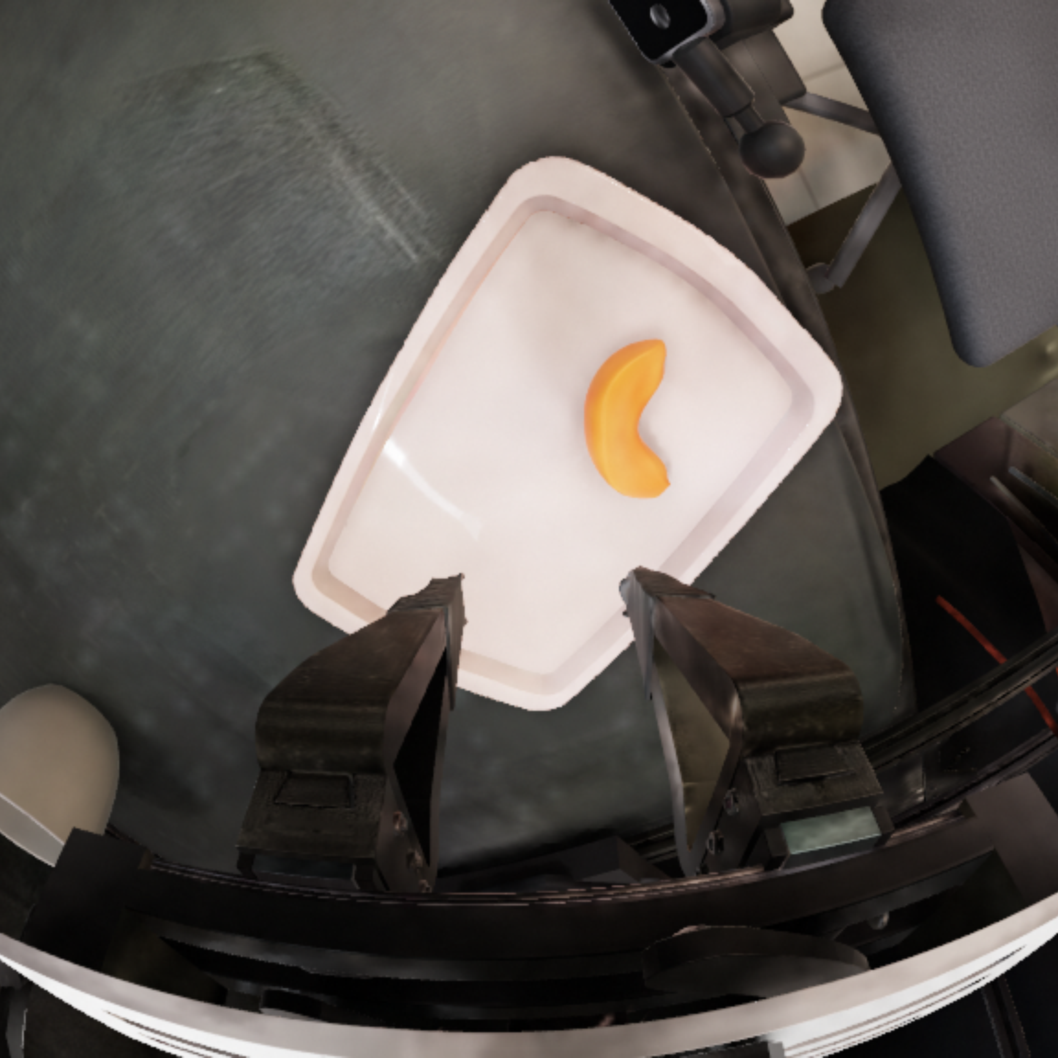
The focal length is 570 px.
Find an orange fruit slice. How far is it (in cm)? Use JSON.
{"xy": [608, 412], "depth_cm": 18.8}
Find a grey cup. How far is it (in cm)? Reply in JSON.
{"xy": [11, 763], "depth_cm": 22.6}
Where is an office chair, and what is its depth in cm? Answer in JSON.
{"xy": [959, 112], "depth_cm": 35.4}
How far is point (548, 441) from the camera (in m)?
0.215
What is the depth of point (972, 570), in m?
0.592
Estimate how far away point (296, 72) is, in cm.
13.9
